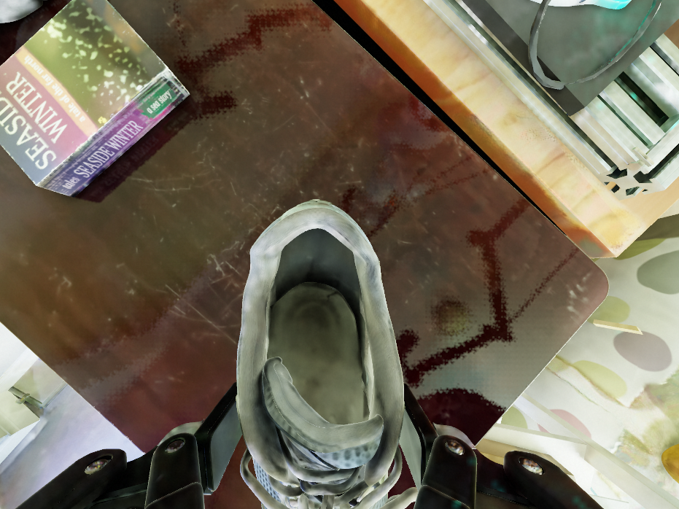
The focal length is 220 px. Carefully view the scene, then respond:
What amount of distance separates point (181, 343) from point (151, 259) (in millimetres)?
96

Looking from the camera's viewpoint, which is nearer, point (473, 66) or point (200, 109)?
point (200, 109)

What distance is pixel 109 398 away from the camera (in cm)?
21.8

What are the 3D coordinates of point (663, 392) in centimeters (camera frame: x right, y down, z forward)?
(92.1, 40.3, 66.0)

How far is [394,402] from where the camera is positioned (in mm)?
87

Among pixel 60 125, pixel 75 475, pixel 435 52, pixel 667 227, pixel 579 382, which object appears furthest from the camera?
pixel 667 227

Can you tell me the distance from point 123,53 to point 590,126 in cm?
46.8

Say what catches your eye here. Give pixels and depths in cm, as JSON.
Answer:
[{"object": "grey shoe", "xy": [301, 365], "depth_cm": 15.8}, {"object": "book", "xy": [75, 110], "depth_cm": 20.8}]

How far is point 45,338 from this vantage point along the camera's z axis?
21.8 cm

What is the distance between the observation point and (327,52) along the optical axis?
0.846 feet

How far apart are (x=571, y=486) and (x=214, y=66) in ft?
1.25

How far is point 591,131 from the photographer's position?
0.25m

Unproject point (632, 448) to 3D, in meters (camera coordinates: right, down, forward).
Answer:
(0.802, 0.540, 0.623)

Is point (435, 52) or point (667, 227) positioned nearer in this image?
point (435, 52)

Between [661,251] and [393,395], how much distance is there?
4.088 feet

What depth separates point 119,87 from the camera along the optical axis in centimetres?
21.2

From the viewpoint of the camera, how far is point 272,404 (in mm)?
85

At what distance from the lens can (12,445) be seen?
854 millimetres
